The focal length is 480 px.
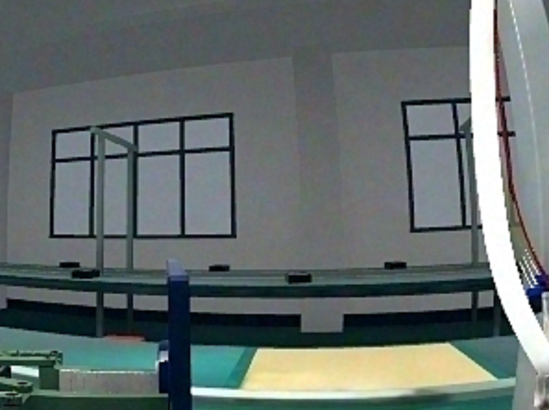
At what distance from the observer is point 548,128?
13.21 inches

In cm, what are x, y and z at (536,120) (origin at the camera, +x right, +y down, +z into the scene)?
(21.0, -6.1, 33.7)

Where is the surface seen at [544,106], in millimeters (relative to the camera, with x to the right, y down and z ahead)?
(219, -73, 337)

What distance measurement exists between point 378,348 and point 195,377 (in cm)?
43.6

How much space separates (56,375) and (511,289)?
273mm

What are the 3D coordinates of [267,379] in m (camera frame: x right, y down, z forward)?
(-0.003, 0.310, 0.819)

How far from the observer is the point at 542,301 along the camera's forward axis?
0.903 feet

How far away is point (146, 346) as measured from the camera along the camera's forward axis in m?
1.067

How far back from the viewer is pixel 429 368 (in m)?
0.847

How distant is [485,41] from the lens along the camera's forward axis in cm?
24.9

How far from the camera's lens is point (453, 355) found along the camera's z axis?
0.925 m

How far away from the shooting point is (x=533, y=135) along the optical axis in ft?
1.110

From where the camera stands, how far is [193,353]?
101.5 centimetres

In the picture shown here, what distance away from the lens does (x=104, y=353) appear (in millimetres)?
965
